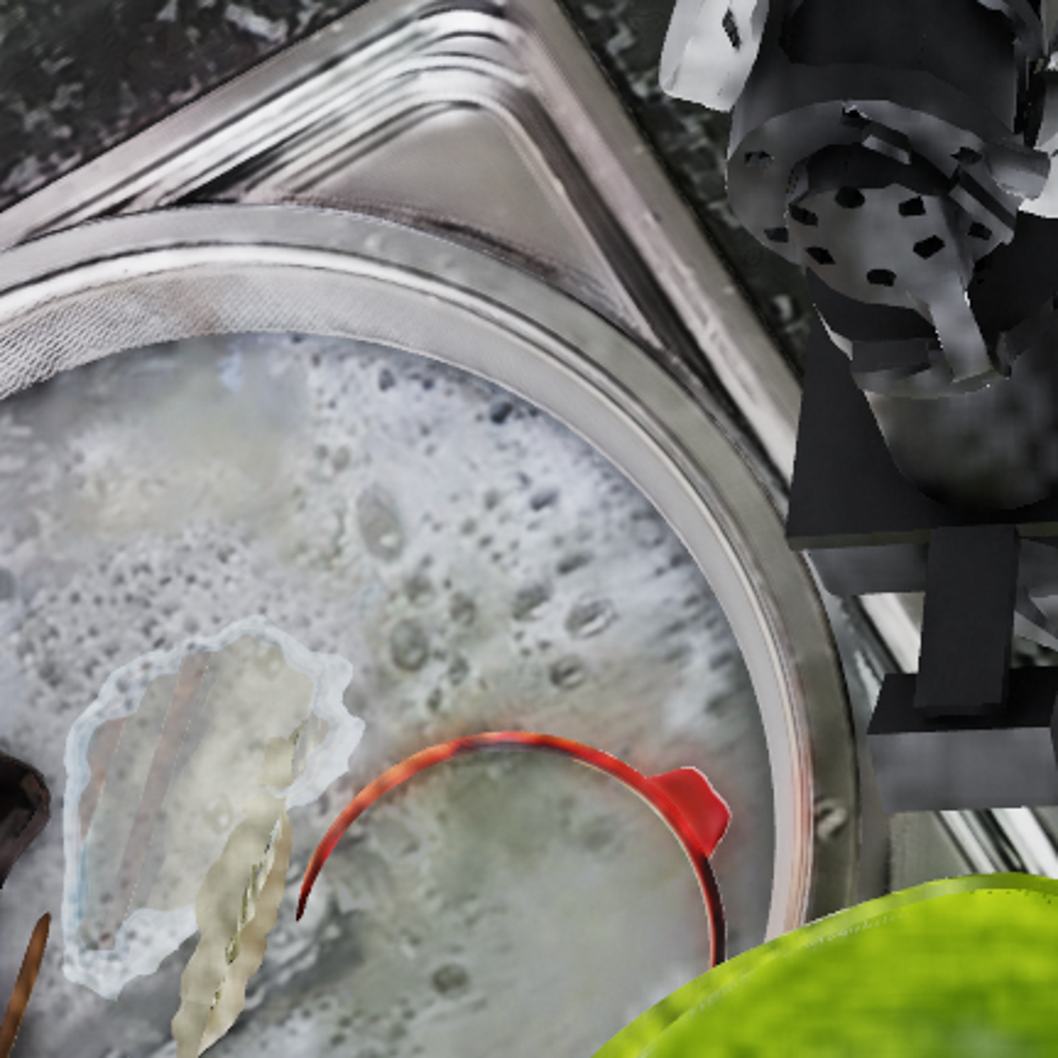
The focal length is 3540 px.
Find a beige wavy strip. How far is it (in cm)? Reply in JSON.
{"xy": [231, 968], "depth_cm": 100.9}
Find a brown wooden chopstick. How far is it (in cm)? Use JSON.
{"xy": [35, 956], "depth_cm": 101.2}
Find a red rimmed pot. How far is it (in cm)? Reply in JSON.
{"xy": [699, 802], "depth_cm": 102.4}
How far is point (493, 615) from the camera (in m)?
1.039
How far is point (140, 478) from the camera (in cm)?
104.5
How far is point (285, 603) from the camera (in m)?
1.038
